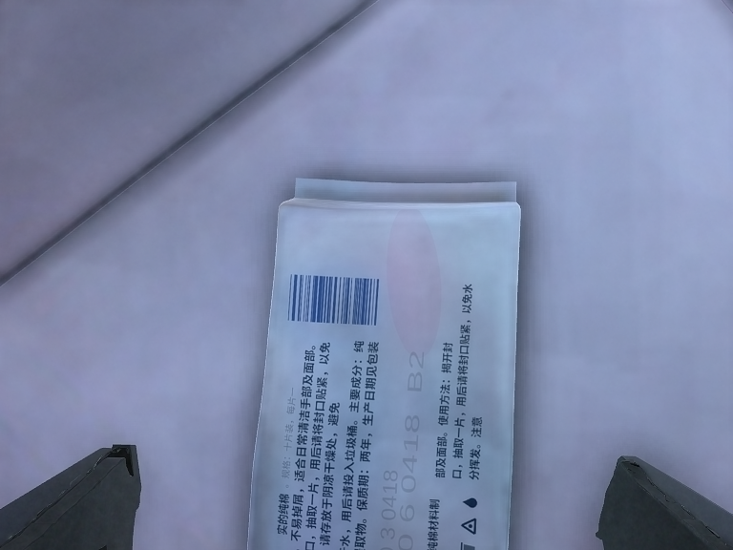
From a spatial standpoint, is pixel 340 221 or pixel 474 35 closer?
pixel 340 221

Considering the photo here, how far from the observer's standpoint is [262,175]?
0.131m

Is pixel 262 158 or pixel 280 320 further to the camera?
pixel 262 158

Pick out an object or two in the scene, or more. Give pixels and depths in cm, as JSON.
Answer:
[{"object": "white tissue pack", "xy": [403, 381], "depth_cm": 10.3}]

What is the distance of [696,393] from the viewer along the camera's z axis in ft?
0.386

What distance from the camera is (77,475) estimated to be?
83 mm

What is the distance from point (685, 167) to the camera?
0.120 m

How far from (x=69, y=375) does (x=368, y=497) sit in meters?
0.072

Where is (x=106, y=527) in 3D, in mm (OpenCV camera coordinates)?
(-35, 34, 84)

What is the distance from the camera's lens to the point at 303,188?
11.8 centimetres

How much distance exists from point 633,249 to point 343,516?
73mm

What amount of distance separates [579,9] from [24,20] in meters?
0.099

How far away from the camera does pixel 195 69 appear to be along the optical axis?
0.371 feet

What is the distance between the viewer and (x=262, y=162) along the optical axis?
0.131 meters

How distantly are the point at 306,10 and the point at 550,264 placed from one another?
68mm

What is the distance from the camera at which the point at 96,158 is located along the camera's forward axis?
0.389ft

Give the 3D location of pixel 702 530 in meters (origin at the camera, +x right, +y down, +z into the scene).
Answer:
(0.037, 0.028, 0.070)
